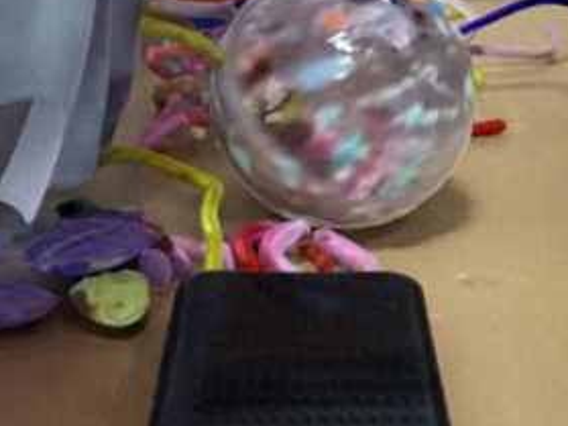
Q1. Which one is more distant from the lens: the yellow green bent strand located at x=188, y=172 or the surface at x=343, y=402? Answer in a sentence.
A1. Of the two, the yellow green bent strand located at x=188, y=172 and the surface at x=343, y=402, the farther is the yellow green bent strand located at x=188, y=172.

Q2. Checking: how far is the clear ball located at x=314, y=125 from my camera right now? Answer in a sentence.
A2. The photo places the clear ball located at x=314, y=125 at a depth of 18.3 in.

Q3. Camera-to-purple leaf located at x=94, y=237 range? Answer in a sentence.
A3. The purple leaf located at x=94, y=237 is at a depth of 18.0 in.

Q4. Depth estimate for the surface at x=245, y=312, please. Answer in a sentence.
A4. The estimated depth of the surface at x=245, y=312 from the camera is 15.7 in.

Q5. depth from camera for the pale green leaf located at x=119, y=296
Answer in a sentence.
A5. In camera coordinates, the pale green leaf located at x=119, y=296 has a depth of 16.8 in.

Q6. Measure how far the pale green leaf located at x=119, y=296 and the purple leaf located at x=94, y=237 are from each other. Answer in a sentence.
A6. The direct distance between the pale green leaf located at x=119, y=296 and the purple leaf located at x=94, y=237 works out to 1.4 in.

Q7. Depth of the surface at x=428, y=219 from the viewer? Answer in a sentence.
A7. The camera sees the surface at x=428, y=219 at a depth of 20.9 in.

